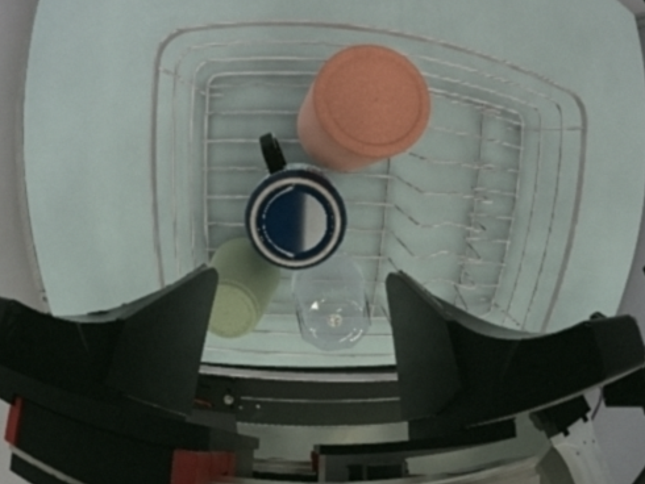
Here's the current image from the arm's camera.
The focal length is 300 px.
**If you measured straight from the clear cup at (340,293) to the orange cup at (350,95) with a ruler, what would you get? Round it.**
6 in

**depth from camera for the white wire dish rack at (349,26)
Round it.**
7 in

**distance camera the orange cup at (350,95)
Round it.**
6 in

